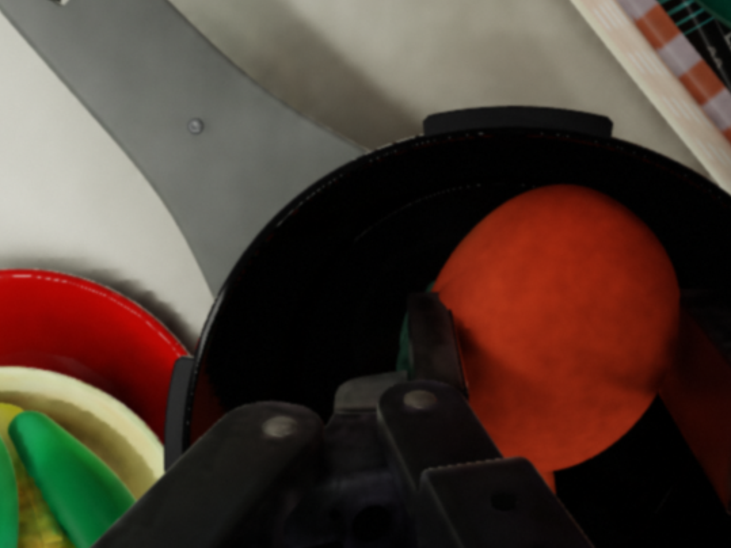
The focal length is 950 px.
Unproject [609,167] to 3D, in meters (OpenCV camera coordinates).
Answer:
(0.045, -0.020, 0.176)

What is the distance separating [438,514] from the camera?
96mm

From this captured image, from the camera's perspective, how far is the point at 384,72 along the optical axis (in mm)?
238

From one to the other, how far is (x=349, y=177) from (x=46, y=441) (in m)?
0.10

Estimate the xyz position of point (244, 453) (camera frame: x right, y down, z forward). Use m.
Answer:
(-0.014, 0.021, 0.111)

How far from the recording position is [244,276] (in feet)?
0.55

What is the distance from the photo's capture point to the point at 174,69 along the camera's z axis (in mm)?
169

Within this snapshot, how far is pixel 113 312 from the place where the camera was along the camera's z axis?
23.1cm

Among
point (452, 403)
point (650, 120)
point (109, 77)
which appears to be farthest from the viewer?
point (650, 120)

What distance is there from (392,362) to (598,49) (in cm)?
9.4

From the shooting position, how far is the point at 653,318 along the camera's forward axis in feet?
0.50

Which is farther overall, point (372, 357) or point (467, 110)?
point (372, 357)

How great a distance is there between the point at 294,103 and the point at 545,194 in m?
0.10

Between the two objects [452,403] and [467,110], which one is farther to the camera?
[467,110]

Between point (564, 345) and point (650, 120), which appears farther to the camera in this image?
point (650, 120)

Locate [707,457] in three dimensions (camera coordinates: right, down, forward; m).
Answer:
(0.053, 0.028, 0.147)

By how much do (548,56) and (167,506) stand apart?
17.2cm

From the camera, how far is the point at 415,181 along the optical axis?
0.687ft

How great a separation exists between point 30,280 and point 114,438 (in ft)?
0.14

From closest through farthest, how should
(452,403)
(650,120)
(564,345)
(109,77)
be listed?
(452,403), (564,345), (109,77), (650,120)

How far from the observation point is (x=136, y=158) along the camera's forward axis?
17.0 cm

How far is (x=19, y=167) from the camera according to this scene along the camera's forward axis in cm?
23.7

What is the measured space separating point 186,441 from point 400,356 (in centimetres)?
4.0
